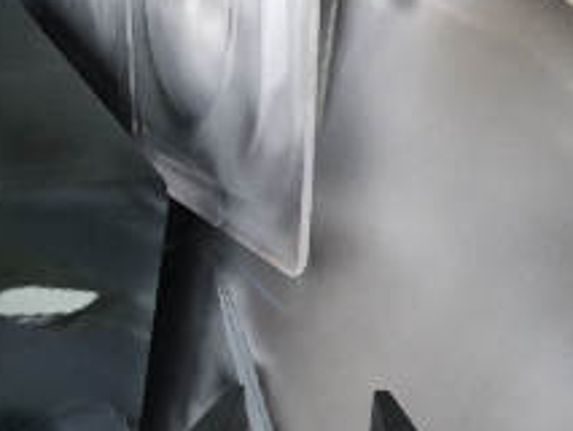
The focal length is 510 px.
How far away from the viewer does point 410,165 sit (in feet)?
0.46

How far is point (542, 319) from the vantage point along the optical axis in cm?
11.6

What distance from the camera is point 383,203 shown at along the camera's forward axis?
0.15m

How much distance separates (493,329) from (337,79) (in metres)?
0.09

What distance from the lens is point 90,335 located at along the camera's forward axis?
21.9 centimetres

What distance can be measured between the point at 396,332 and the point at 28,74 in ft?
0.67

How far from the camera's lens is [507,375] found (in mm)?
126

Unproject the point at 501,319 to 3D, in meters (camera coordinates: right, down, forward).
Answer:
(0.056, 0.026, 0.125)

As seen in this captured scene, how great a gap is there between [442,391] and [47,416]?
17.9 cm

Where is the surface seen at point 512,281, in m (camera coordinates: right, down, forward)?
(0.057, 0.016, 0.121)

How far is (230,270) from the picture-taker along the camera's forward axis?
0.768 ft

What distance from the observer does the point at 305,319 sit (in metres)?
0.19

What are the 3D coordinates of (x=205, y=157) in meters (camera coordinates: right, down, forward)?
(-0.028, -0.022, 0.195)

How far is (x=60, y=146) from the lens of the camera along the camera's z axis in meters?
0.20

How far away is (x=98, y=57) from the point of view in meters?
0.33
